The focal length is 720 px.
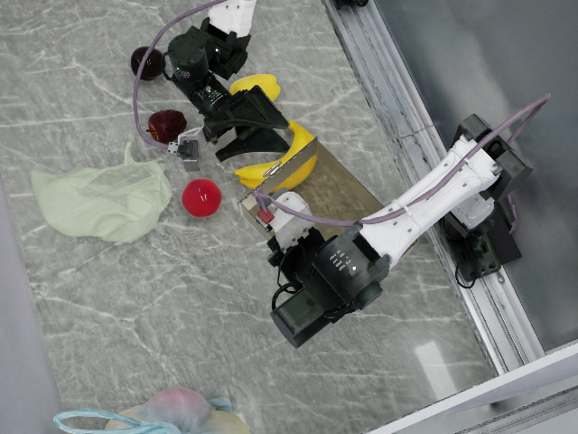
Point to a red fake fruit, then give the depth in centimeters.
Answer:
(206, 204), 127.4 centimeters

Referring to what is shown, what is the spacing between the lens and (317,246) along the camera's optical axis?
980mm

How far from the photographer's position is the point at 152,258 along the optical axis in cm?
130.5

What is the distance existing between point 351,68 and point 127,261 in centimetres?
60.5

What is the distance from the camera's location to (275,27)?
1468mm

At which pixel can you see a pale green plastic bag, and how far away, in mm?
(71, 211), 1194 mm

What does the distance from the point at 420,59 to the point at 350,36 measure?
0.490 ft

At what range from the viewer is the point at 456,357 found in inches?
48.92

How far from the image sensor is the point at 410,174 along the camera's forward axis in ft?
4.455

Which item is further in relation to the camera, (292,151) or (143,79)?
(143,79)

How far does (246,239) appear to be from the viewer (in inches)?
51.82

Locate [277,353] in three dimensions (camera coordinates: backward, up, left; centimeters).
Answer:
(-124.6, -23.6, 2.0)

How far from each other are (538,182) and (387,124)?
0.990 ft

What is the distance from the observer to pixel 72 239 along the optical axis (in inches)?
51.86

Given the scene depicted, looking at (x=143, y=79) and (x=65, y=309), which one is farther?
(x=143, y=79)

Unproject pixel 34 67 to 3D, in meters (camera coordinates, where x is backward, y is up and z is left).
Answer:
(-1.439, 0.298, 0.507)

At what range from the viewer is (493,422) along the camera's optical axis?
49.38 inches

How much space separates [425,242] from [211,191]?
1.307 feet

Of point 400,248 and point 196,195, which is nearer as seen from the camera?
point 400,248
